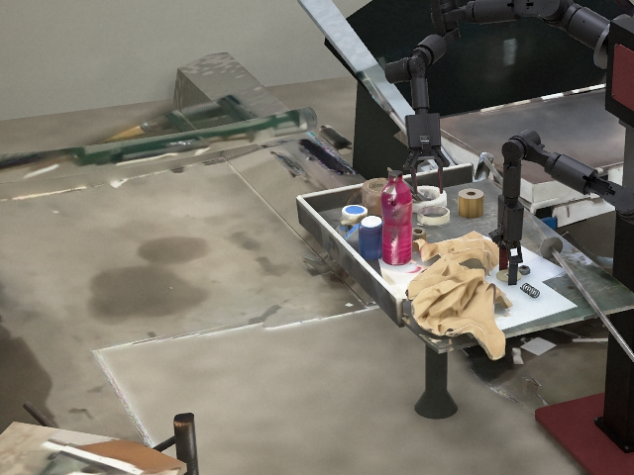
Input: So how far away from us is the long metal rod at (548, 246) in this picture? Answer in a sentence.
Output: That's 4.36 meters.
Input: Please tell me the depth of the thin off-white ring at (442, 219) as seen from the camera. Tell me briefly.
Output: Approximately 4.58 meters.
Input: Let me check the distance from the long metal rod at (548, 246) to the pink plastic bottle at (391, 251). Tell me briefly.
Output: Best guess: 0.43 meters.
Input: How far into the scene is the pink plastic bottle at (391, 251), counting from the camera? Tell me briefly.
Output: Depth: 4.34 meters.
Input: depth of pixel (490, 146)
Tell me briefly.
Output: Somewhere near 5.08 meters.
